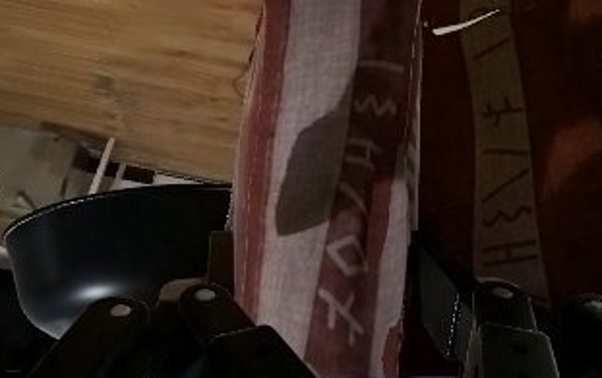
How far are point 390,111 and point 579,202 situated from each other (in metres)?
0.075

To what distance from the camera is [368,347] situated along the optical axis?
0.516 ft

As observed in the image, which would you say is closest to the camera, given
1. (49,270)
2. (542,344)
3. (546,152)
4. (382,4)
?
(542,344)

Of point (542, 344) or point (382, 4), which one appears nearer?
point (542, 344)

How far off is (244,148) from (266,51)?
4.1 cm

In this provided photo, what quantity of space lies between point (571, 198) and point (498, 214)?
2.4cm

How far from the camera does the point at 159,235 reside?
26.9 centimetres

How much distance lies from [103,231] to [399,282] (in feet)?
0.558

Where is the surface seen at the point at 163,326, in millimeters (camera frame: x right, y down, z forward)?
(-31, 31, 115)

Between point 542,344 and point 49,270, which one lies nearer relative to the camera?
point 542,344

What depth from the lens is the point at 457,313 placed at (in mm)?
138

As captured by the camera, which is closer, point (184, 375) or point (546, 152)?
point (184, 375)

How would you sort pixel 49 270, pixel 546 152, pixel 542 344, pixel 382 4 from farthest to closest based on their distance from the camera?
pixel 49 270, pixel 546 152, pixel 382 4, pixel 542 344

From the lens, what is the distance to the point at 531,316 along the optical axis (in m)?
0.119

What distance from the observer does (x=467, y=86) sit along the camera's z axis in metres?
0.251

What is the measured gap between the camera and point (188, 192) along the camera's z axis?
275 millimetres

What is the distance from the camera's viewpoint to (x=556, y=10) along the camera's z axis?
0.232 metres

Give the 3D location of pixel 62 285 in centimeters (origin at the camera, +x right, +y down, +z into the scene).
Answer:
(-12.8, 5.2, 26.9)

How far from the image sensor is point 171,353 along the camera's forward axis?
0.113 m

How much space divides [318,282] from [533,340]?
71 millimetres

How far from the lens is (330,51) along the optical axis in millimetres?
190

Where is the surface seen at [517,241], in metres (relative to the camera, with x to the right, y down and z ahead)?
(0.075, 0.019, 0.198)
